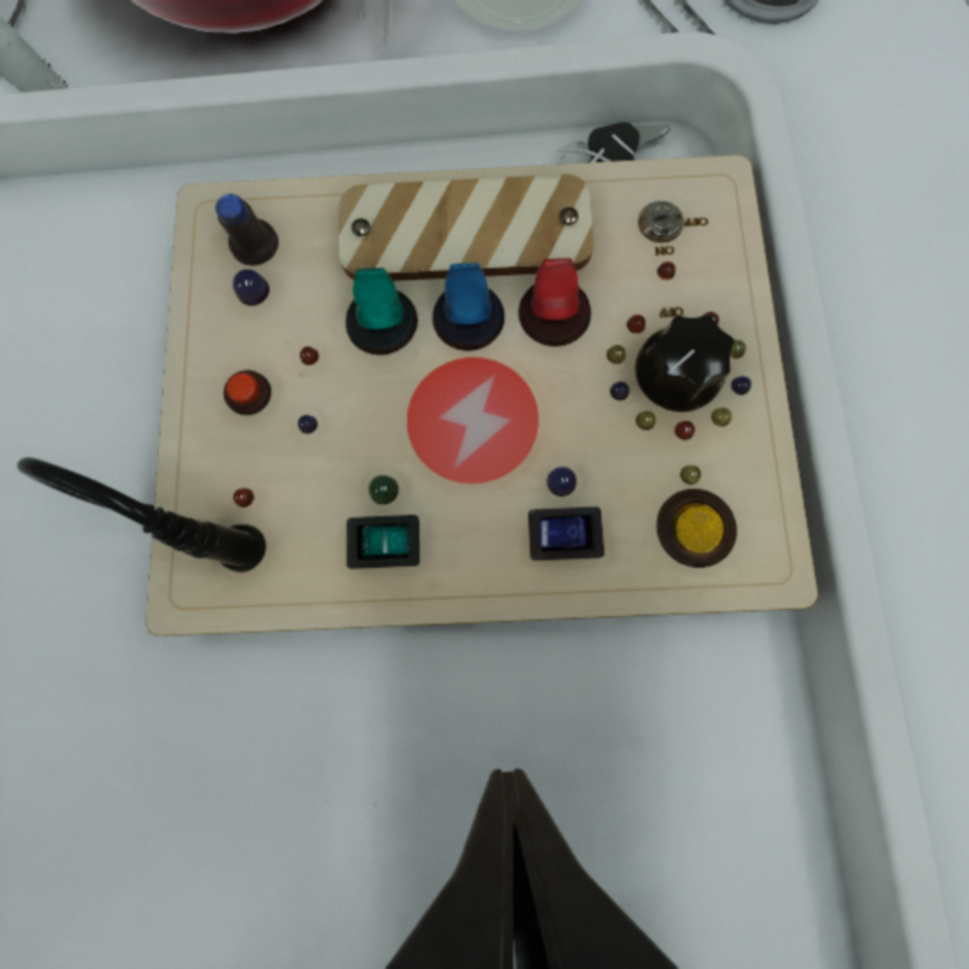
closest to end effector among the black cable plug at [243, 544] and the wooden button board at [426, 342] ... black cable plug
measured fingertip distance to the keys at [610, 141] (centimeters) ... 22.2
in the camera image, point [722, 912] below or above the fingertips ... below
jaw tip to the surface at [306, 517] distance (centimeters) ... 9.8
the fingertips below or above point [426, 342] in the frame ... below
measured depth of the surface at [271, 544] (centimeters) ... 17.2
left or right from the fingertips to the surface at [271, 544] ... left
